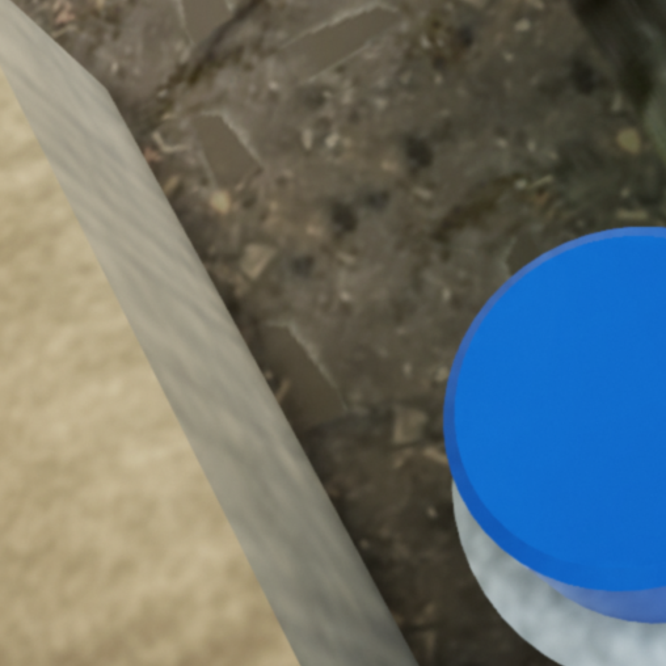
Prompt: What is the distance between the camera and the spot at (x=396, y=497)?
Response: 43.0 cm

Prompt: From where this photo was taken, how far away is the spot at (x=283, y=227)?
Response: 47.5 cm

Prompt: Estimate depth: the spot at (x=102, y=553).
Response: 34.1 cm

Prompt: Give the 3D distance separating the spot at (x=396, y=497) and the spot at (x=283, y=227).
Response: 9.4 cm

